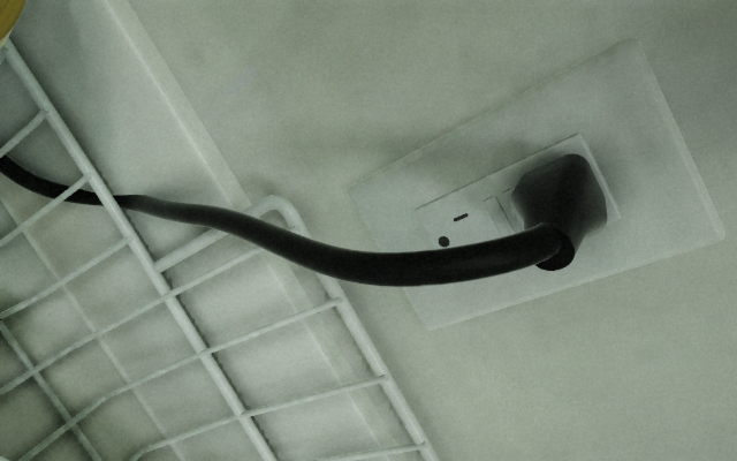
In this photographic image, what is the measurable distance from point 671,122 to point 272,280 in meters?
0.171

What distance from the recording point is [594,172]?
0.543 ft

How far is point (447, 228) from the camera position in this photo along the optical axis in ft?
0.637

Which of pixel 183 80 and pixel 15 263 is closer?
pixel 183 80

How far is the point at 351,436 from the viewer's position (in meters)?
0.252

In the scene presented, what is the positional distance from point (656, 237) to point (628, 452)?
9.8cm

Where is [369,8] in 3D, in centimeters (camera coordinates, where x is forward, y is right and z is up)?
(18.2, 0.0, 8.1)

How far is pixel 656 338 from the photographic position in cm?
18.5

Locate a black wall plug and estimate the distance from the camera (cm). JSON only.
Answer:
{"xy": [555, 187], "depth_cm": 14.8}

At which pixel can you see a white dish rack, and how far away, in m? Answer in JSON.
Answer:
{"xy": [385, 376], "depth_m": 0.214}

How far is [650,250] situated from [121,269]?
0.257 metres

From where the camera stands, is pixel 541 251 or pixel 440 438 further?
pixel 440 438

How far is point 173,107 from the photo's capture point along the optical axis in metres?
0.221

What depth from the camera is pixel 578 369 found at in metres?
0.202

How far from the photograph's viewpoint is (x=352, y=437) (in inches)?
9.93

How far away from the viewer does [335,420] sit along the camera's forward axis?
0.253m

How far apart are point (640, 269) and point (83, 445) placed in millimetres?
294

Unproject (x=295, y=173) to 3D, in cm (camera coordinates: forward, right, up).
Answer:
(22.1, -3.3, 2.5)

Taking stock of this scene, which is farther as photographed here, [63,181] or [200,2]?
[63,181]
